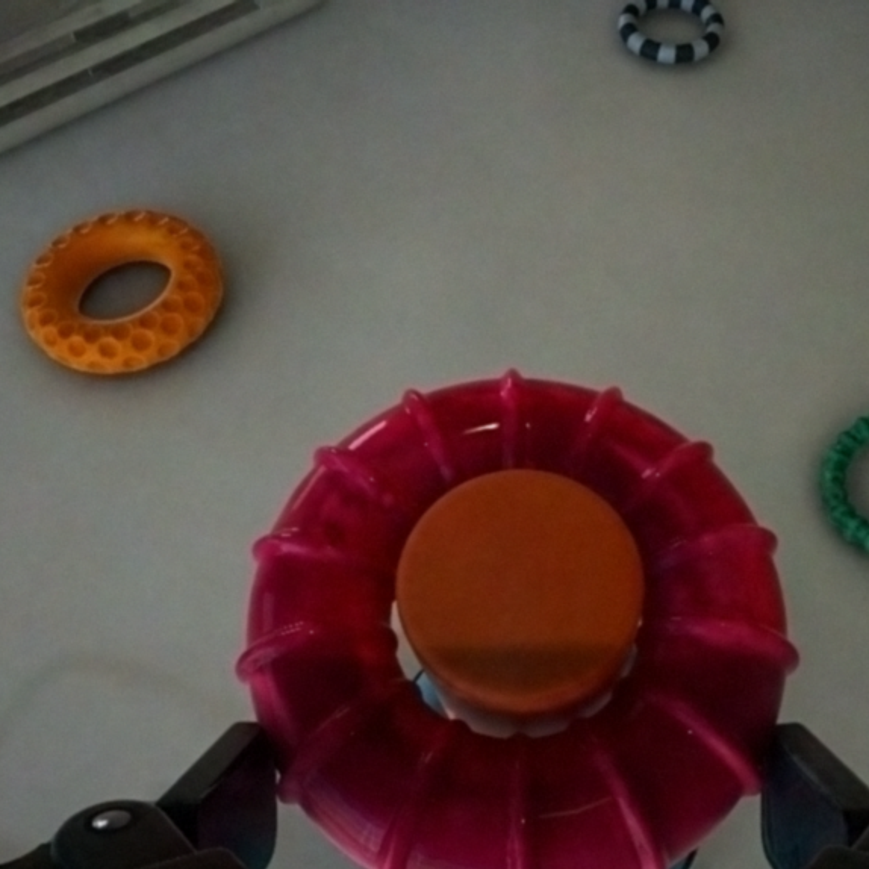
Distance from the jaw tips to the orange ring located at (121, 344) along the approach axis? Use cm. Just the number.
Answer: 22.2
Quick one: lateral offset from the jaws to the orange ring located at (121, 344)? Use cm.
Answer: left: 16.7
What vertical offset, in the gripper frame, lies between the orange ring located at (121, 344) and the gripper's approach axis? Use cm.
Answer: up: 9.7
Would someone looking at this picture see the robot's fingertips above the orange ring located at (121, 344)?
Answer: no
